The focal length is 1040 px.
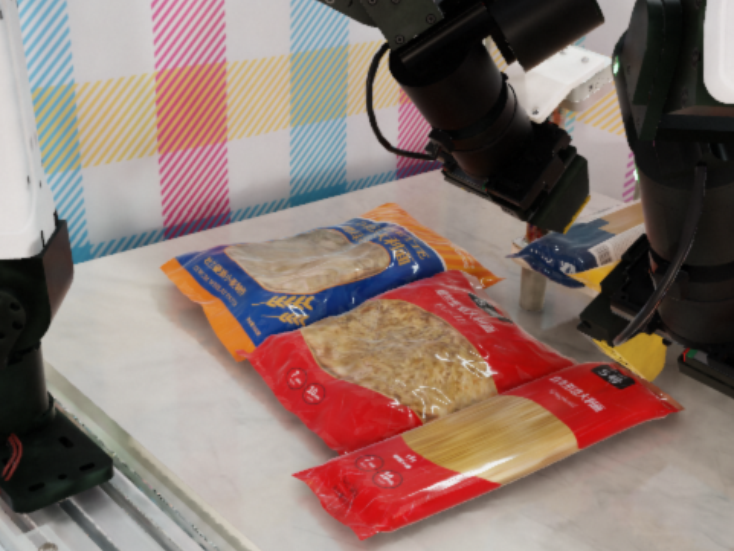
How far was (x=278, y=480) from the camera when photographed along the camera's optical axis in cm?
72.8

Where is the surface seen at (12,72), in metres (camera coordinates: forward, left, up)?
(0.632, 0.211, 0.121)

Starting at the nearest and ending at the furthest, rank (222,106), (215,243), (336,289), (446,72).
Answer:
(446,72) < (336,289) < (215,243) < (222,106)

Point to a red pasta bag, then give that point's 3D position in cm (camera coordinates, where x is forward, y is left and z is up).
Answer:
(423,472), at (69.7, -3.8, -13.3)

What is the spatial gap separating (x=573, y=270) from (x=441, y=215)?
0.342 meters

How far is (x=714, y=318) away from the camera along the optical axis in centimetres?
48.4

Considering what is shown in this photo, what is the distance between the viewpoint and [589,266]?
2.822ft

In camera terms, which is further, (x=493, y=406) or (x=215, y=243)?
(x=215, y=243)

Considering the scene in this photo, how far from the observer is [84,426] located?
819 mm

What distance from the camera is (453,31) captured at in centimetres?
62.4

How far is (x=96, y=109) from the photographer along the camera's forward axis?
1.069m

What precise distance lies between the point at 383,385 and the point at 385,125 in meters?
0.622

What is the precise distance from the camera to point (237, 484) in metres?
0.722

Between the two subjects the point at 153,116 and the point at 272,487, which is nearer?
the point at 272,487

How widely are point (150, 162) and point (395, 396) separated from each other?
48.8 cm

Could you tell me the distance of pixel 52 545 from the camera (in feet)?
2.143

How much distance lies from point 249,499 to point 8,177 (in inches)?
10.26

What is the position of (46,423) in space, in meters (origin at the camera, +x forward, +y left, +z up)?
(0.740, 0.225, -0.104)
